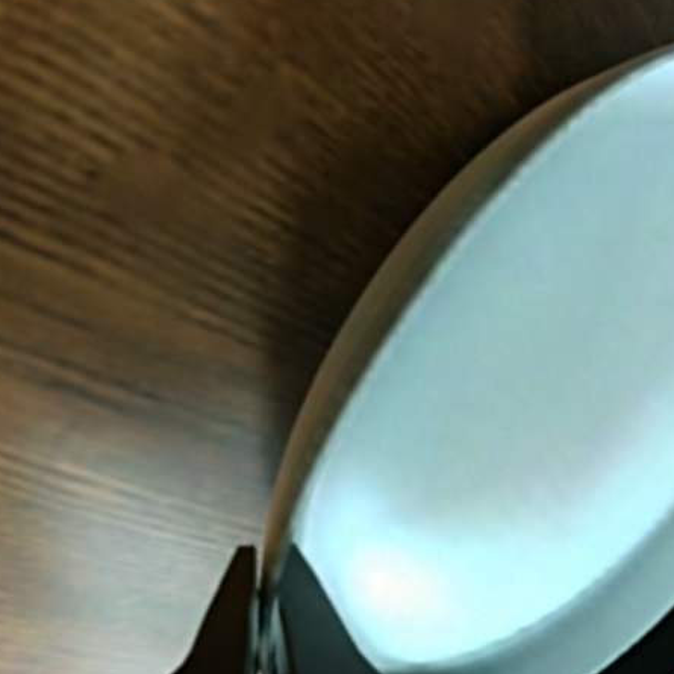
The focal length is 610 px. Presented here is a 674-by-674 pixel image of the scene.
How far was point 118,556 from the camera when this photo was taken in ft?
0.35

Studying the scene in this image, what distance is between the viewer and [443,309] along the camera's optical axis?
9.5 cm

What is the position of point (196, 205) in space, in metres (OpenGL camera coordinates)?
(-0.020, 0.019, -0.083)

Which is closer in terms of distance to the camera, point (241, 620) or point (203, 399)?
point (241, 620)

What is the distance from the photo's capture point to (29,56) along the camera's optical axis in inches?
2.49

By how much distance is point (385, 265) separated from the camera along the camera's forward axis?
81 millimetres

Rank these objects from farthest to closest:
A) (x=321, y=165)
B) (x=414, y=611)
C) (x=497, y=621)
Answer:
(x=497, y=621) > (x=414, y=611) > (x=321, y=165)

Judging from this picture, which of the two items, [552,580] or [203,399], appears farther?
[552,580]

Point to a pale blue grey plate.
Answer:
[542,408]

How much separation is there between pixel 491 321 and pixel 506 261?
0.01m

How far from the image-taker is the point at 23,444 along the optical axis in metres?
0.09

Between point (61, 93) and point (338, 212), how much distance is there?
1.78 inches

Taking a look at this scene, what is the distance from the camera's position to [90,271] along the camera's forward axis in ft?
0.26

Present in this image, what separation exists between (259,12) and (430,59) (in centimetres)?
2.9

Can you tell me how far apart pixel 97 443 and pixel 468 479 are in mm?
71

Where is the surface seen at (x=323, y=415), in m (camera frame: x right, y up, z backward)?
(-0.002, -0.009, -0.071)

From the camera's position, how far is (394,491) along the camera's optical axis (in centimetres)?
10.9

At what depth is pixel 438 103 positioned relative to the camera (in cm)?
9.3
